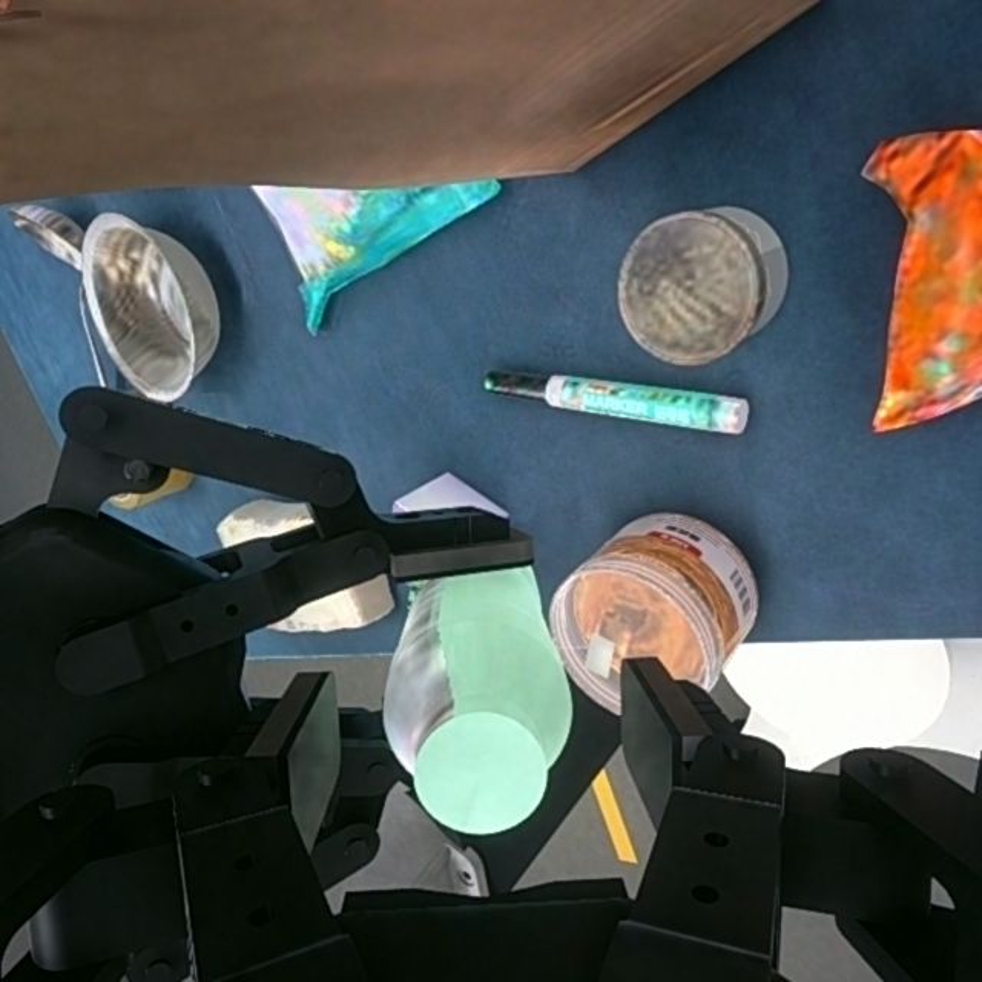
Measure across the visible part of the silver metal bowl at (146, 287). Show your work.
Real span ≈ 12.5 cm
Opposite edges: (107, 213), (190, 380)
Apparent span = √((190 - 107)² + (380 - 213)²) = 186 px
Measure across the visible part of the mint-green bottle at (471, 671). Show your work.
Real span ≈ 3.4 cm
Opposite edges: (388, 675), (563, 667)
Apparent span = √((563 - 388)² + (675 - 667)²) = 175 px
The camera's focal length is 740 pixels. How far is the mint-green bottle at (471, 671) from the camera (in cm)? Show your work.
Depth = focal length · real span / apparent span = 740 · 3.4 / 175 = 14.4 cm
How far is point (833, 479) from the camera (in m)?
0.326
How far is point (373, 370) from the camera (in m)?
0.474
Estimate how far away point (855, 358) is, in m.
0.303
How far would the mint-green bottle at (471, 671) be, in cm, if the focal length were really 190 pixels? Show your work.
Depth = focal length · real span / apparent span = 190 · 3.4 / 175 = 3.7 cm
